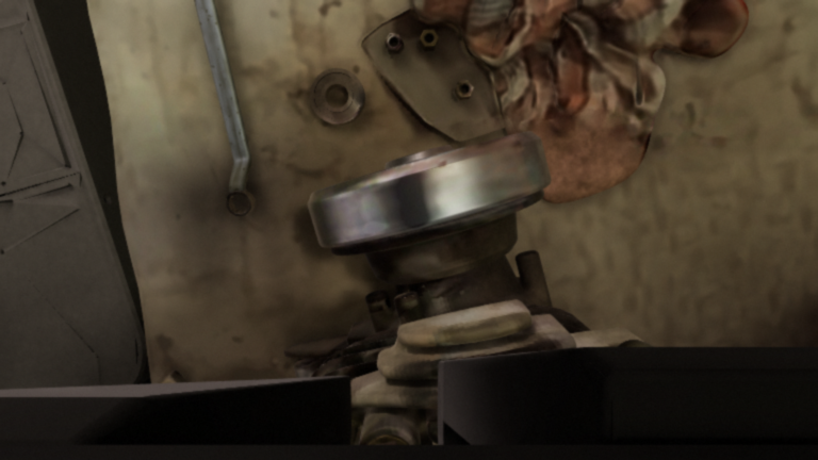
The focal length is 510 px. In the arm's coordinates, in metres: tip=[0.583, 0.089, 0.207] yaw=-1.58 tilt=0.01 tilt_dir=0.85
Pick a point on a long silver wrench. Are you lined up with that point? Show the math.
Long silver wrench: at (214, 47)
Going straight down, the gripper lands at: (405, 270)
Gap right in the image ≈ -0.120 m
Gap up in the image ≈ 0.126 m
Image right, in the arm's axes = (cos(yaw), sin(yaw)) = (cos(-1.58), sin(-1.58)) = (-0.009, -1.000)
Image up, in the arm's axes = (-sin(yaw), cos(yaw)) = (1.000, -0.009)
Move = gap right × image right + gap up × image up = -0.120 × (-0.009, -1.000) + 0.126 × (1.000, -0.009) = (0.127, 0.119) m
Target = tip + move = (0.583, 0.089) + (0.127, 0.119) = (0.710, 0.208) m
Distance to move = √(0.127² + 0.119²) = 0.174 m
Lined up (within 0.02 m)? 0.174 ≥ 0.02, so no
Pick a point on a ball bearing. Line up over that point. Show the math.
Ball bearing: at (332, 80)
Going straight down, the gripper lands at: (405, 270)
Gap right in the image ≈ -0.047 m
Gap up in the image ≈ 0.107 m
Image right, in the arm's axes = (cos(yaw), sin(yaw)) = (cos(-1.58), sin(-1.58)) = (-0.009, -1.000)
Image up, in the arm's axes = (-sin(yaw), cos(yaw)) = (1.000, -0.009)
Move = gap right × image right + gap up × image up = -0.047 × (-0.009, -1.000) + 0.107 × (1.000, -0.009) = (0.107, 0.046) m
Target = tip + move = (0.583, 0.089) + (0.107, 0.046) = (0.690, 0.135) m
Distance to move = √(0.107² + 0.046²) = 0.116 m
Lined up before the move (within 0.02 m)? 0.116 ≥ 0.02, so no
